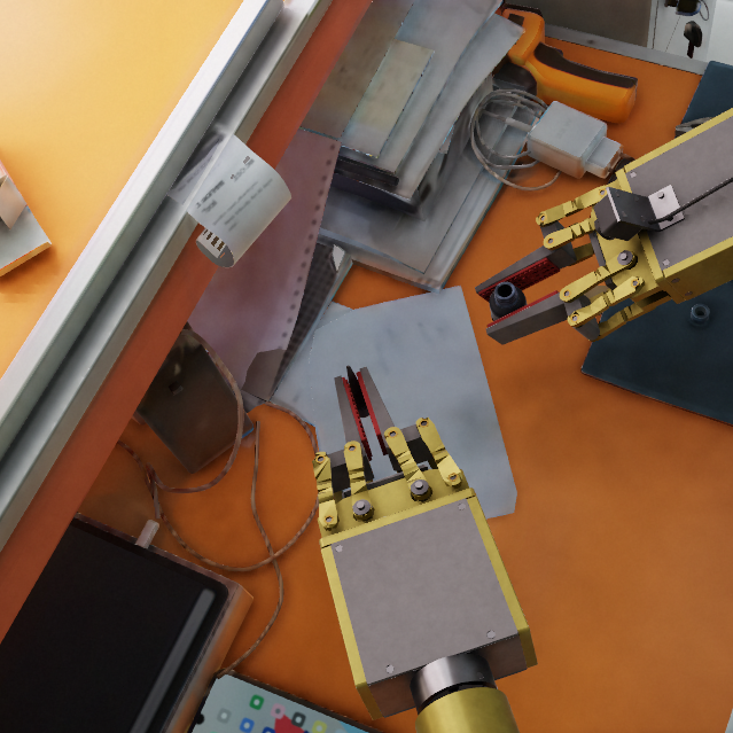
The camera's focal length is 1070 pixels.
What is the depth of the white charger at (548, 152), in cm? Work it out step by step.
Physical size ≈ 8.1 cm
Edge pixels: (537, 190), (563, 104)
Size in the image = sqrt((563 - 537)^2 + (190 - 104)^2) = 90 px
Depth = focal length * physical size / size in the image = 1070 * 8.1 / 90 = 96.3 cm
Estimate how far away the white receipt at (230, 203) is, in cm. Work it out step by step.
Physical size ≈ 6.4 cm
Edge pixels: (196, 243), (266, 162)
Size in the image = sqrt((266 - 196)^2 + (243 - 162)^2) = 107 px
Depth = focal length * physical size / size in the image = 1070 * 6.4 / 107 = 64.0 cm
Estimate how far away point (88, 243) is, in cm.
60.3
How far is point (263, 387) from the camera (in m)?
0.91
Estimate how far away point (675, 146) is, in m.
0.69
